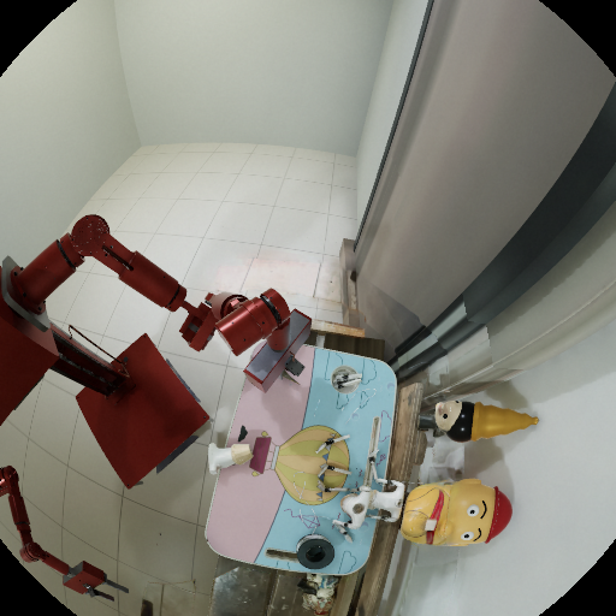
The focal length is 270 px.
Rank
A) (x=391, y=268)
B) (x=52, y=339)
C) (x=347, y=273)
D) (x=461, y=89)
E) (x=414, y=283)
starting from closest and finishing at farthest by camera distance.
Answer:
1. (x=52, y=339)
2. (x=461, y=89)
3. (x=414, y=283)
4. (x=391, y=268)
5. (x=347, y=273)

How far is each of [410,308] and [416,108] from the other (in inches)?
29.65

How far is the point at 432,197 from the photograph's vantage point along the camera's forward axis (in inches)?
27.21

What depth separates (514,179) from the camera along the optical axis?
35.3cm

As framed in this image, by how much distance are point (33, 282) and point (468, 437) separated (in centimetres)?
93.1

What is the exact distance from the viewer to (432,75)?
1.894 feet

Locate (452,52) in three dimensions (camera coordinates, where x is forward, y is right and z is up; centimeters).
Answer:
(43.2, 42.7, 75.4)

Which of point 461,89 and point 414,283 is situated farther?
point 414,283

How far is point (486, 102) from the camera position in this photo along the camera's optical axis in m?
0.376

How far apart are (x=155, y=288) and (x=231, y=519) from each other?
1.792 feet

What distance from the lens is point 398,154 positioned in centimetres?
94.6

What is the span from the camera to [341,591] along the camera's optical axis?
47.6 cm

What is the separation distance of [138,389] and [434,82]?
1.722 m

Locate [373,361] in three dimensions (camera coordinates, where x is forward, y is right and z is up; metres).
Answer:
(0.706, 0.181, -0.148)

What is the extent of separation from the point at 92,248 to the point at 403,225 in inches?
37.57

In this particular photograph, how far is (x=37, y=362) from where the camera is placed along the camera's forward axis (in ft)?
1.128

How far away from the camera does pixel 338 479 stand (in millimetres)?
543

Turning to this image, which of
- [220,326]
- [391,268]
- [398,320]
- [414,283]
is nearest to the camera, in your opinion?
[220,326]

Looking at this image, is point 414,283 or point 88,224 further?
point 414,283

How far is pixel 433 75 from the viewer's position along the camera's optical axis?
1.870 ft

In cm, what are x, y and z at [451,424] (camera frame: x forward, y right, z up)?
(47.3, 30.8, -24.9)

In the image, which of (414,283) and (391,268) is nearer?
(414,283)

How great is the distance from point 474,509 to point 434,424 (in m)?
0.232
